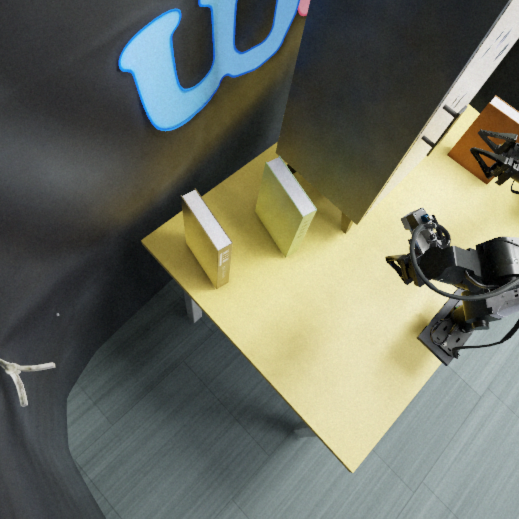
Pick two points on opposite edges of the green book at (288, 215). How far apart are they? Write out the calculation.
True size: about 19.2 cm
Endpoints: (263, 176), (303, 237)
Size in pixels = sqrt((303 - 263)^2 + (237 - 176)^2) = 73 px
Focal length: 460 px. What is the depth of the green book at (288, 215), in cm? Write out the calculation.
Distance from the camera = focal length * true size / size in pixels = 460 * 19.2 / 73 = 121.0 cm
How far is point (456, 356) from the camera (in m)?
1.116
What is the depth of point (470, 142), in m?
1.468
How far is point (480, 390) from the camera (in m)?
2.016
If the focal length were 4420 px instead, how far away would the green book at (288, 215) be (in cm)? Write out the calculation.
Distance from the camera = focal length * true size / size in pixels = 4420 * 19.2 / 73 = 1162.5 cm
